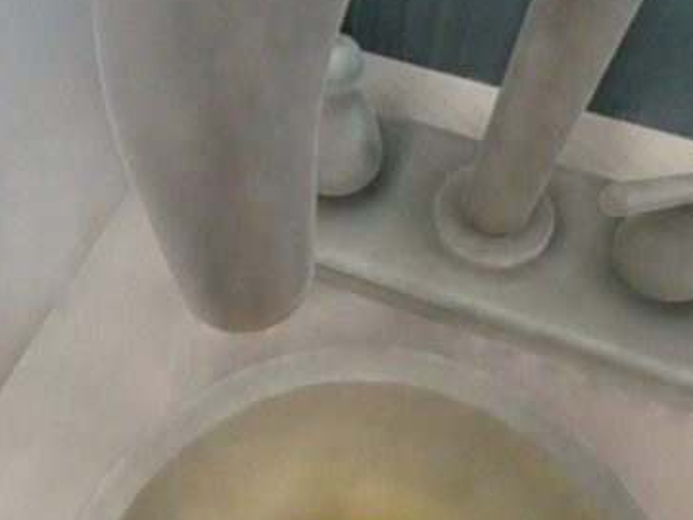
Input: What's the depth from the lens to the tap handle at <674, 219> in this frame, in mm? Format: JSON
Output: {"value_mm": 147}
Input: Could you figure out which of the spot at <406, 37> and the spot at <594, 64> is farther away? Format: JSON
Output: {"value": "spot at <406, 37>"}
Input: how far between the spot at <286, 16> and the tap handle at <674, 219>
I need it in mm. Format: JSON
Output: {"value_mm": 136}
